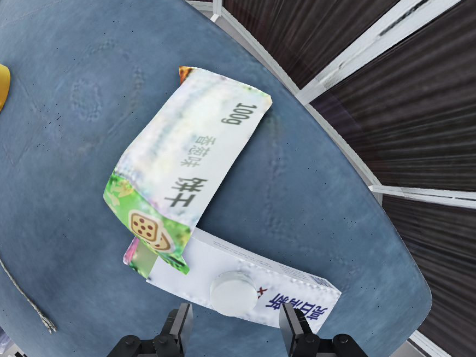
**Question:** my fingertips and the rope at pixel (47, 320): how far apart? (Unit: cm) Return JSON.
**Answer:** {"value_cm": 31.9}

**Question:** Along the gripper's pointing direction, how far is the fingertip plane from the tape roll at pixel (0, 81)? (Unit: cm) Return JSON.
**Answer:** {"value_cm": 4.0}

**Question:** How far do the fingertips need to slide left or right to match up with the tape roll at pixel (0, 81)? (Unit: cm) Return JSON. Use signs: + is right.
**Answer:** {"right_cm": -33.8}

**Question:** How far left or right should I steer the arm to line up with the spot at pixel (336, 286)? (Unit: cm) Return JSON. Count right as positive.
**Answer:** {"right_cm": 12.7}

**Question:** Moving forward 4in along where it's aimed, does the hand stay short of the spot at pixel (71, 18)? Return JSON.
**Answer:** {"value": false}

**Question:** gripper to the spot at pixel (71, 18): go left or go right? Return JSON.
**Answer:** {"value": "left"}

